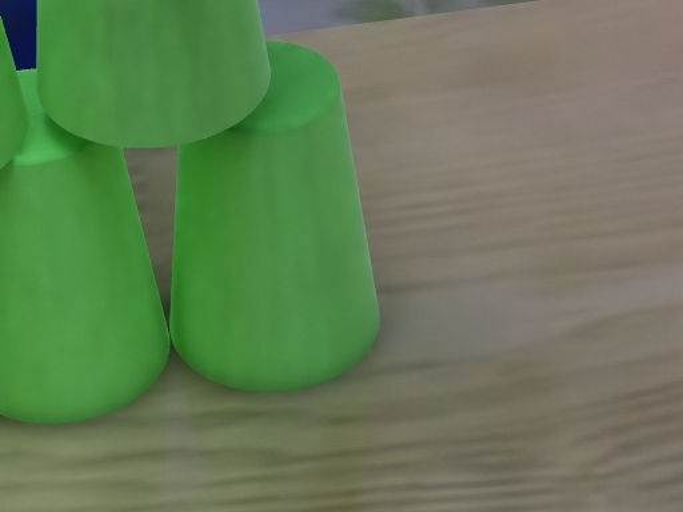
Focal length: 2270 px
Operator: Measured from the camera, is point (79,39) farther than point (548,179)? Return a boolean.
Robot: False
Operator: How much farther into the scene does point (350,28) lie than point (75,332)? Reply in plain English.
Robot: How much farther point (350,28) is than point (75,332) from the camera: 6.4 inches.
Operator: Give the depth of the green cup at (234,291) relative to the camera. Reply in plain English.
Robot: The distance from the camera to the green cup at (234,291) comes out to 24.5 inches.
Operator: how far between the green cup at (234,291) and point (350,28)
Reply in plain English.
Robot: The segment joining the green cup at (234,291) and point (350,28) has a length of 7.2 inches.
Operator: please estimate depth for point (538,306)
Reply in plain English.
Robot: From the lens, point (538,306) is about 26.2 inches away.
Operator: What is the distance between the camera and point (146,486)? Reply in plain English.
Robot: Point (146,486) is at a depth of 24.1 inches.
